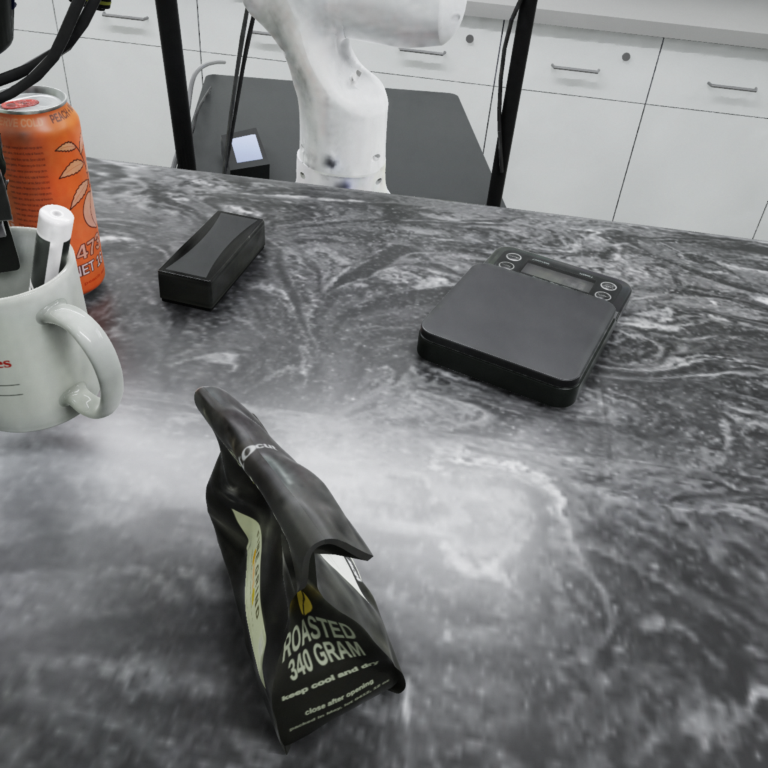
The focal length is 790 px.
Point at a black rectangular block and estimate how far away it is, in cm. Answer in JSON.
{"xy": [199, 276], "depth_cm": 63.4}
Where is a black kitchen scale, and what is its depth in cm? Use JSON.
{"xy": [491, 335], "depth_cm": 60.2}
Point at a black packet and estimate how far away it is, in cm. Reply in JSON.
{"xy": [305, 661], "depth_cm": 34.8}
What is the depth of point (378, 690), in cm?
38.3
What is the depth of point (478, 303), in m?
0.636
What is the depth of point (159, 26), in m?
1.151
